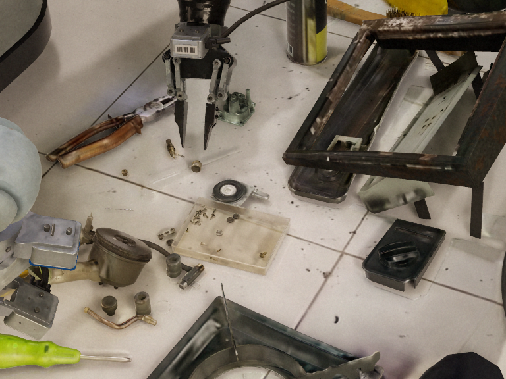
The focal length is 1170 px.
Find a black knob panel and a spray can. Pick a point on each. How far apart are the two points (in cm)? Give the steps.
Black knob panel: at (399, 253), depth ≈ 138.9 cm
Spray can: at (306, 45), depth ≈ 167.4 cm
Difference across the image ≈ 30.4 cm
Depth difference = 167.4 − 138.9 = 28.5 cm
Distance = √(difference across the image² + depth difference²) = √(30.4² + 28.5²) = 41.7 cm
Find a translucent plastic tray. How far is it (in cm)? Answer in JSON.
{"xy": [248, 230], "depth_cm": 144.9}
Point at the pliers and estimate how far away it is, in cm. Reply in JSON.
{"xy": [151, 108], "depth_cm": 160.8}
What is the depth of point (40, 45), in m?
1.62
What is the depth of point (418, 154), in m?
1.40
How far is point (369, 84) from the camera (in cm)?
165.8
